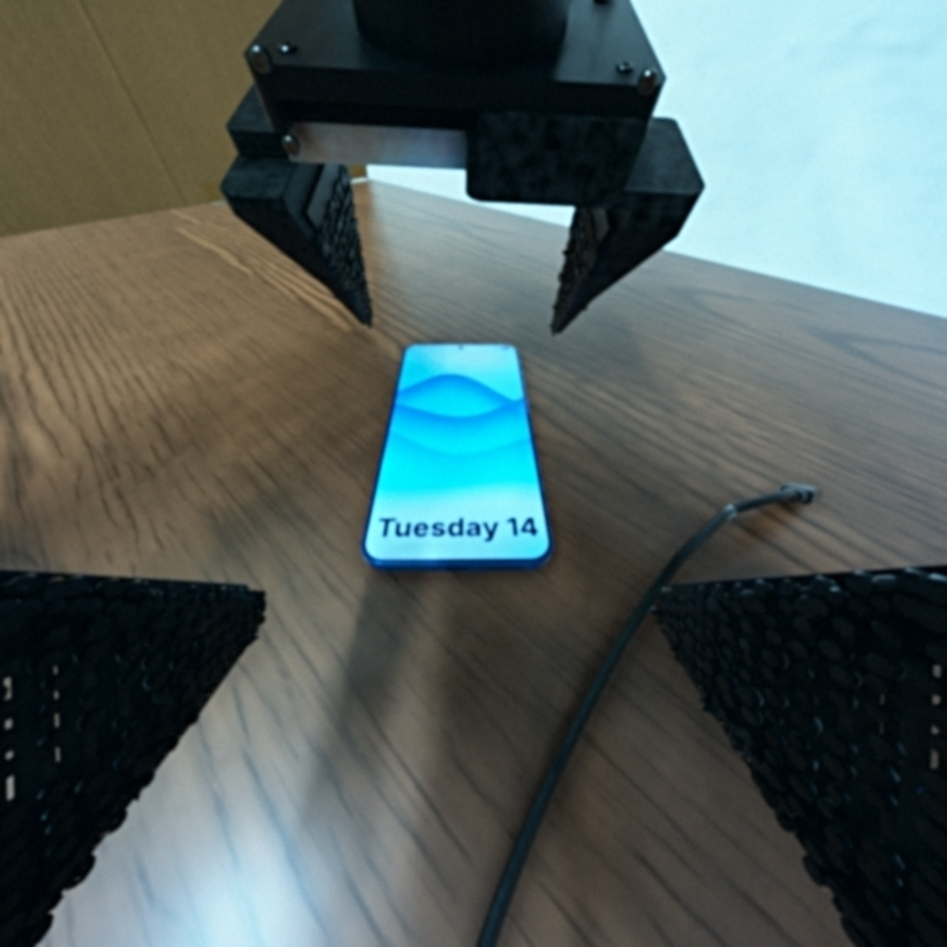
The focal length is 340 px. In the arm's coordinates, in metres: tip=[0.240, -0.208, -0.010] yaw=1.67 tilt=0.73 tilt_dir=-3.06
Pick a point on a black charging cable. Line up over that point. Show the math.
Black charging cable: pixel (611, 660)
Going straight down, the gripper lands at: (462, 658)
Error right in the picture ≈ 0.045 m
Error up in the picture ≈ -0.003 m
Picture right, in the arm's axes = (cos(yaw), sin(yaw)) = (cos(1.67), sin(1.67)) = (-0.099, 0.995)
Picture up, in the arm's axes = (-sin(yaw), cos(yaw)) = (-0.995, -0.099)
Move = error right × picture right + error up × picture up = 0.045 × (-0.099, 0.995) + (-0.003) × (-0.995, -0.099) = (-0.001, 0.045) m
Target = tip + move = (0.240, -0.208) + (-0.001, 0.045) = (0.239, -0.163) m
Length of the move = √((-0.001)² + 0.045²) = 0.045 m
Lined up before the move (within 0.02 m)? 0.045 ≥ 0.02, so no
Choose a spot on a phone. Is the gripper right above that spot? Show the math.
Phone: pixel (457, 428)
Going straight down, the gripper lands at: (462, 658)
Error right in the picture ≈ -0.004 m
Error up in the picture ≈ 0.105 m
Picture right, in the arm's axes = (cos(yaw), sin(yaw)) = (cos(1.67), sin(1.67)) = (-0.099, 0.995)
Picture up, in the arm's axes = (-sin(yaw), cos(yaw)) = (-0.995, -0.099)
Move = error right × picture right + error up × picture up = -0.004 × (-0.099, 0.995) + 0.105 × (-0.995, -0.099) = (-0.104, -0.014) m
Target = tip + move = (0.240, -0.208) + (-0.104, -0.014) = (0.136, -0.222) m
Length of the move = √((-0.104)² + (-0.014)²) = 0.105 m
Lined up (within 0.02 m)? 0.105 ≥ 0.02, so no
